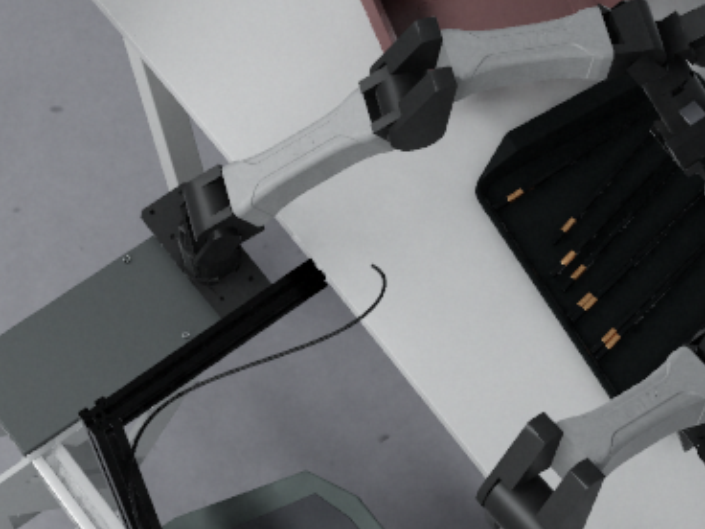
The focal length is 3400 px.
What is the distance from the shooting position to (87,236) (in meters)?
4.750

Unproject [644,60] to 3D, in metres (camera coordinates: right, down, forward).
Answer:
(0.313, -0.219, 3.636)

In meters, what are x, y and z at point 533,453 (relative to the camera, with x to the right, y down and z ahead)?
(0.173, 0.180, 3.243)

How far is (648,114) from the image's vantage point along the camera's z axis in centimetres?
391.3

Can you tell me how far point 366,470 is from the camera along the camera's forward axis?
4.555 meters

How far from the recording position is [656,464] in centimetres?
372.7

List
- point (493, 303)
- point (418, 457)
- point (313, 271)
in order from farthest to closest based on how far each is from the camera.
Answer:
point (418, 457) > point (493, 303) > point (313, 271)

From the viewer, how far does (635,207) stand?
3.858m

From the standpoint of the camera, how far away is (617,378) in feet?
12.378

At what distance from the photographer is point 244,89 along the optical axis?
398.4 centimetres

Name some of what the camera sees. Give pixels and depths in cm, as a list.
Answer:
- black tray [577,117]: 389.5 cm

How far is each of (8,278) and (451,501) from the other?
0.707 metres

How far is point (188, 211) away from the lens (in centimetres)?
376.4

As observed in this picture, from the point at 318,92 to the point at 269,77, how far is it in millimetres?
63

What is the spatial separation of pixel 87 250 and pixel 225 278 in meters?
0.922

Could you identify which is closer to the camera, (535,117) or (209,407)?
(535,117)

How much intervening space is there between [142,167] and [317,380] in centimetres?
41.9
